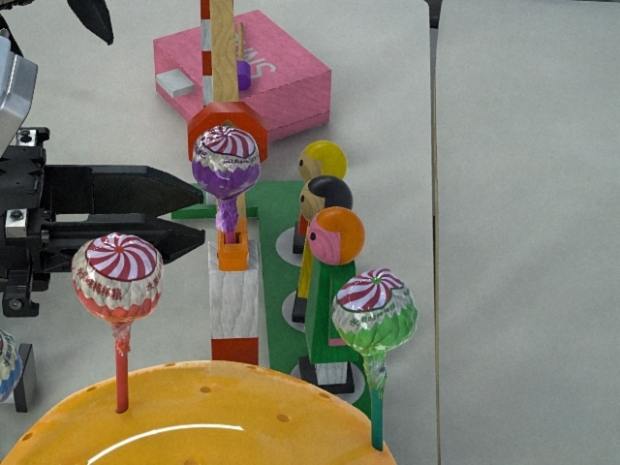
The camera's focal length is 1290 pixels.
Tell me the distance from the camera to the purple tipped stick at (246, 69). Use inches. A rough figure will do. Number only.
36
Tell me the distance from the viewpoint to the green lollipop at (363, 322). Use inches. A rough figure will do. Number only.
16
So how far away from us is the bar at (220, 30) in this picture? Use inches. A rough figure will do. Number only.
26
